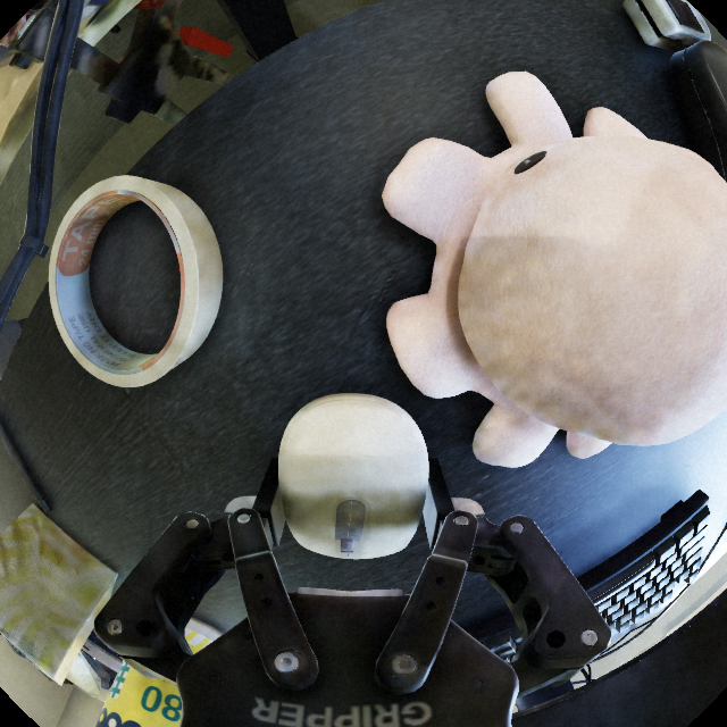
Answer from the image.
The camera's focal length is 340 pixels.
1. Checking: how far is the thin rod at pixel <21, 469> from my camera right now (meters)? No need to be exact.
around 0.17 m
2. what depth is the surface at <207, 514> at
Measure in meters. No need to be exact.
around 0.18 m
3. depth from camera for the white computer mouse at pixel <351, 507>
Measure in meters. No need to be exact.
around 0.12 m
